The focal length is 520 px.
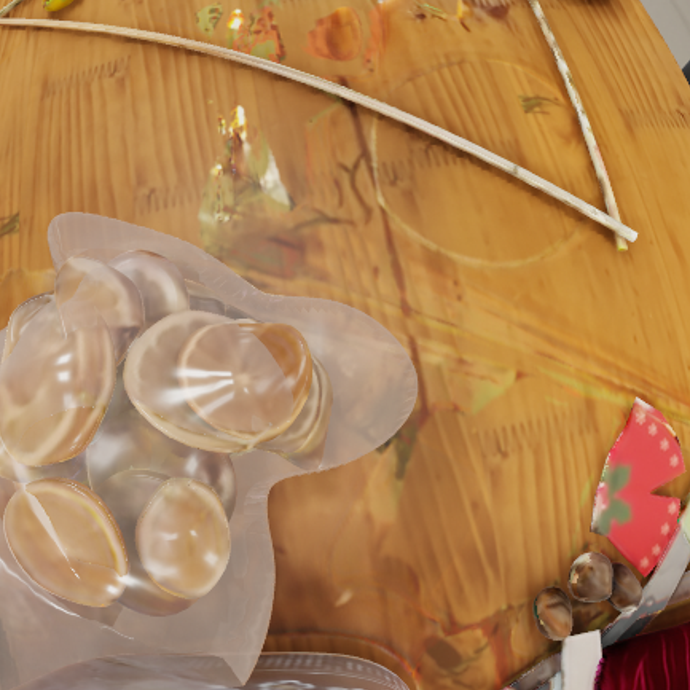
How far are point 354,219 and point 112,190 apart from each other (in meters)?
0.128

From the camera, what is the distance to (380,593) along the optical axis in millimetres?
211

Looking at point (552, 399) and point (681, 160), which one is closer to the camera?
point (552, 399)

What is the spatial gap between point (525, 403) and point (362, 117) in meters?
0.165

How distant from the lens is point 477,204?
245 mm

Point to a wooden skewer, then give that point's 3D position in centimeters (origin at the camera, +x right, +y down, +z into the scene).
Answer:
[548,188], at (10.0, -7.8, 23.6)

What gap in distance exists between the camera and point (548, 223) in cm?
24.4

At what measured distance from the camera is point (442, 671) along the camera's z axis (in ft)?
0.668

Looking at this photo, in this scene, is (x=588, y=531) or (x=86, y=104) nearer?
(x=588, y=531)

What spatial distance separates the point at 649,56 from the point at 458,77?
0.480 ft

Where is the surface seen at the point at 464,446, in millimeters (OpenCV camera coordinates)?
(53, 45, 224)

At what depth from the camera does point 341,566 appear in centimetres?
21.4

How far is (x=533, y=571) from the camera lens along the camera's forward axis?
21.3 centimetres

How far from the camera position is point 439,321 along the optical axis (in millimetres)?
234

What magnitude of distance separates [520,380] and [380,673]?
0.472ft

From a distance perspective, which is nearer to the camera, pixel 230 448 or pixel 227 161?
pixel 230 448

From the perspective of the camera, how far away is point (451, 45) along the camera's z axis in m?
0.266

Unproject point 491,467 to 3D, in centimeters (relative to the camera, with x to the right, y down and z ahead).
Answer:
(6.6, 5.4, 22.2)
